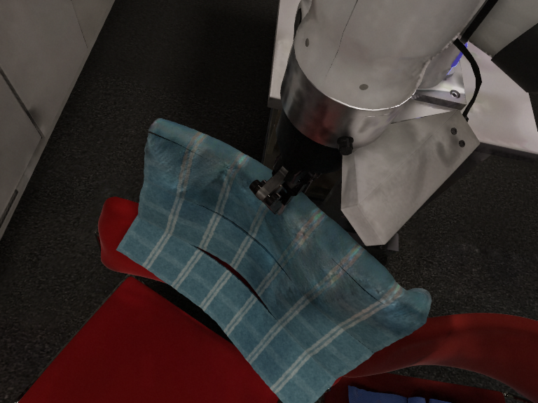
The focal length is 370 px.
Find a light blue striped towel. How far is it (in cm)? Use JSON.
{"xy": [349, 303], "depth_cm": 43.1}
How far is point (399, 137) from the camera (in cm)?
28.1
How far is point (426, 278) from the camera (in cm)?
144.3
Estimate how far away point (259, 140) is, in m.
1.603
